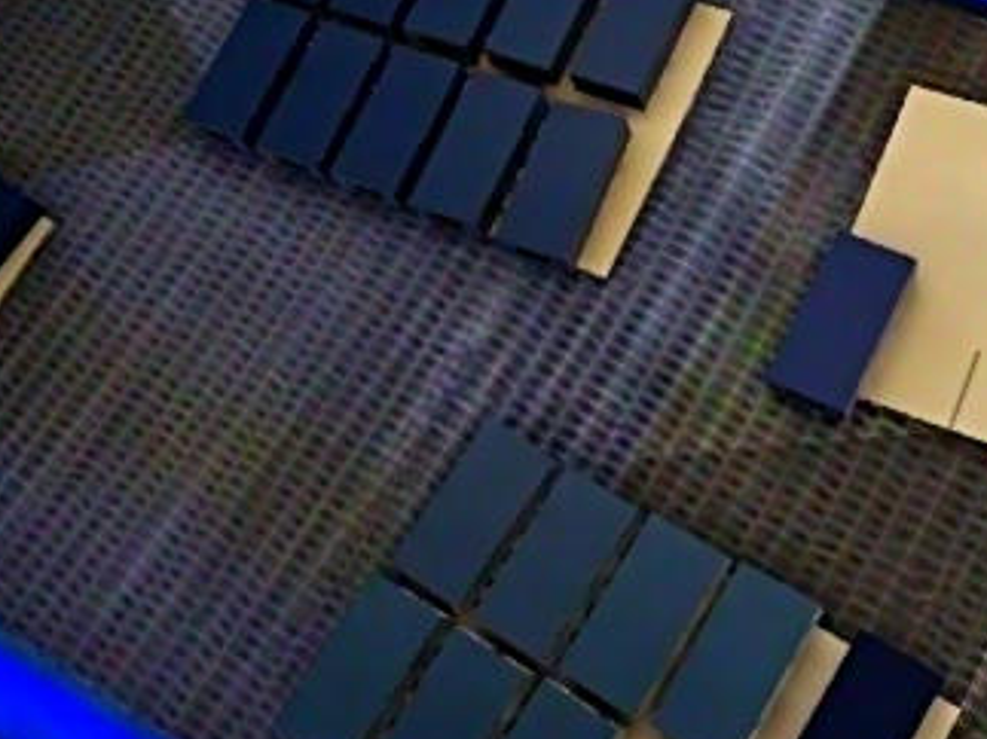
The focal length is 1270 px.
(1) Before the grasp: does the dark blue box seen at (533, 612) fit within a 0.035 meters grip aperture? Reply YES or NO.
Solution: NO
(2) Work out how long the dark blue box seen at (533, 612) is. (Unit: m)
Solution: Around 0.153 meters long.
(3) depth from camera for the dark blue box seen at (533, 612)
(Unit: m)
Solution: 1.077 meters.
